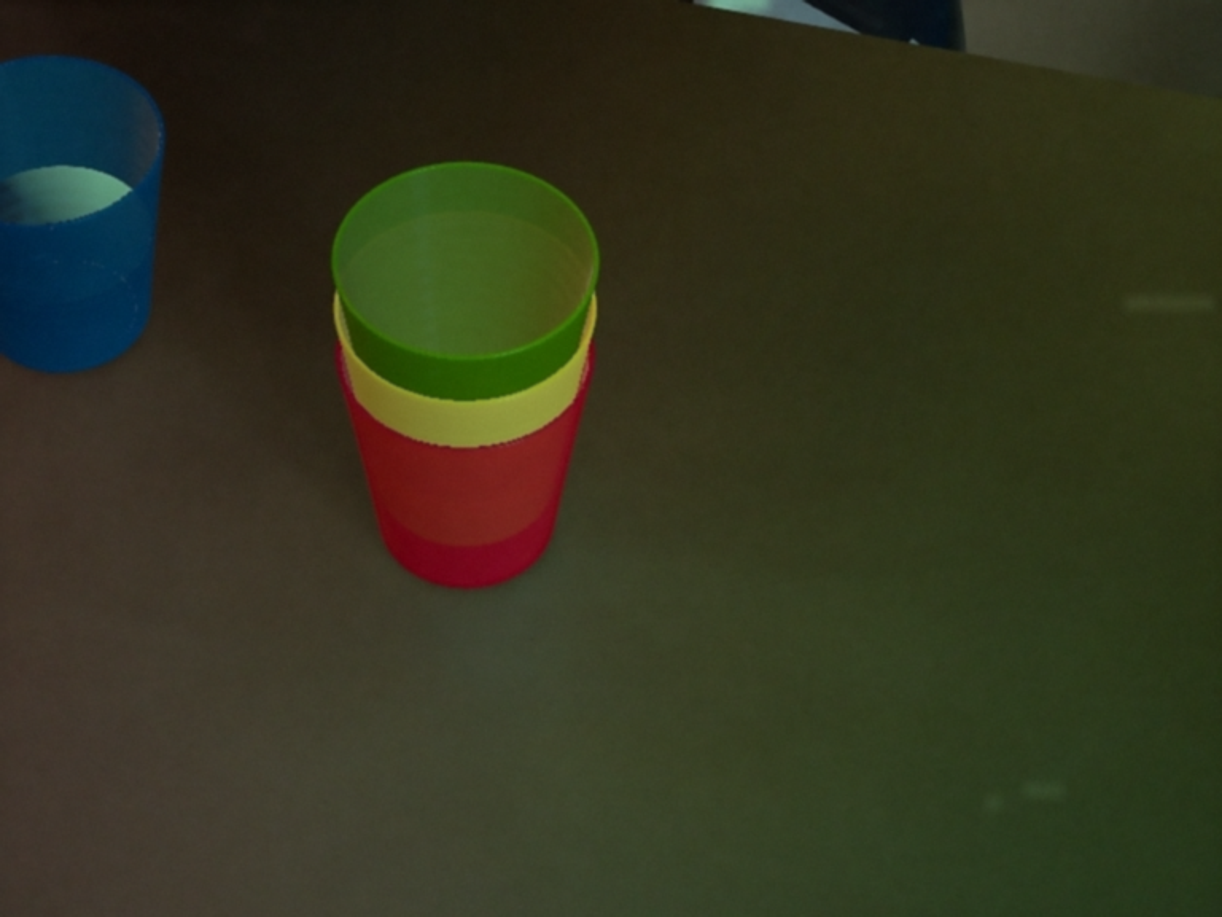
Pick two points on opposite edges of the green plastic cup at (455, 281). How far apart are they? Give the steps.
Actual size: about 7.6 cm
Endpoints: (334, 281), (596, 281)
Size in pixels = 596 - 334 = 262 px
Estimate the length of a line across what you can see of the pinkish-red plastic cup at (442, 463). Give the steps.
Actual size: about 6.3 cm
Endpoints: (363, 464), (569, 463)
Size in pixels = sqrt((569 - 363)^2 + (464 - 463)^2) = 206 px
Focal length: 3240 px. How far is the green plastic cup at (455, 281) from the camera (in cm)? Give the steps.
Distance from the camera = focal length * actual size / size in pixels = 3240 * 7.6 / 262 = 94.0 cm
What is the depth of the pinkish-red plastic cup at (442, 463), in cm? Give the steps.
Distance from the camera = focal length * actual size / size in pixels = 3240 * 6.3 / 206 = 99.1 cm
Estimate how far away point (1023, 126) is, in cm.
116.2
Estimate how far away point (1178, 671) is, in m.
1.007
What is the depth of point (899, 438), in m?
1.065
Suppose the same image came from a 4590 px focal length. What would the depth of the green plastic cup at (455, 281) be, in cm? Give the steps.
Distance from the camera = focal length * actual size / size in pixels = 4590 * 7.6 / 262 = 133.1 cm
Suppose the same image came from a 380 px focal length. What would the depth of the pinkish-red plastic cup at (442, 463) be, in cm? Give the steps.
Distance from the camera = focal length * actual size / size in pixels = 380 * 6.3 / 206 = 11.6 cm
